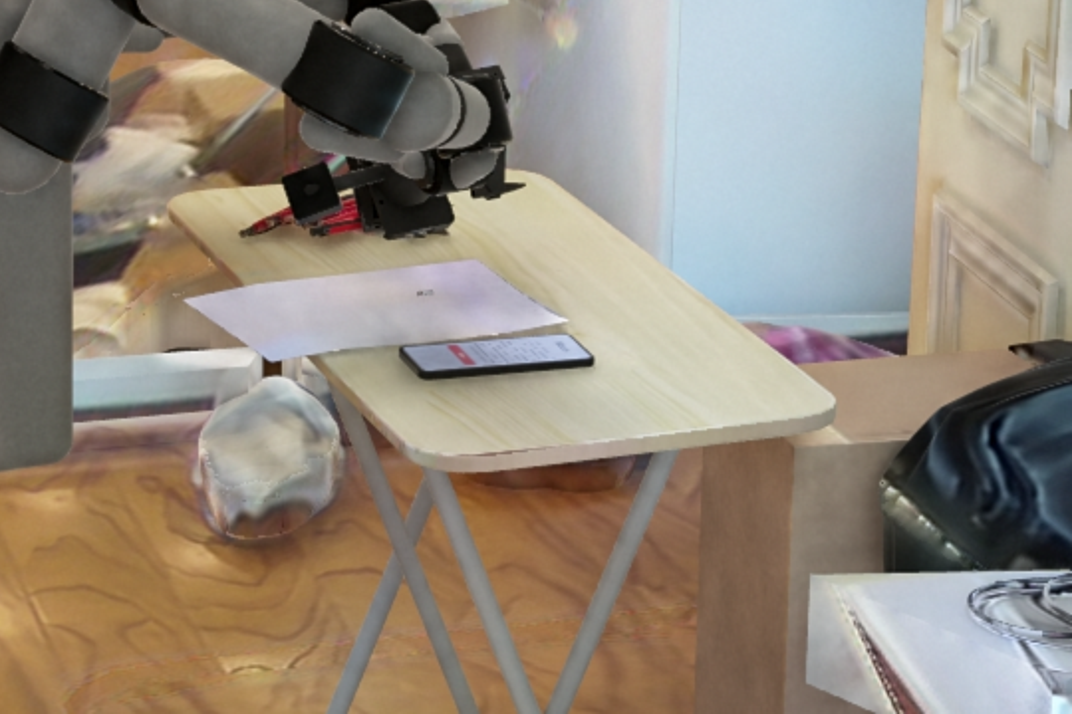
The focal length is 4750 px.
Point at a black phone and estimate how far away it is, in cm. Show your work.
Pixel: (435, 357)
Edges: (404, 364), (587, 349)
Apparent size = √((587 − 404)² + (364 − 349)²) = 184 px
Real size ≈ 16.3 cm
Distance = focal length × real size / apparent size = 4750 × 16.3 / 184 = 420.8 cm
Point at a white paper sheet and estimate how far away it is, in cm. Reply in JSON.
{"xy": [257, 322], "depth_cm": 420.5}
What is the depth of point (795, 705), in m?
4.235
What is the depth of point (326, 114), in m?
3.619
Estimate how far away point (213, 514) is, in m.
5.669
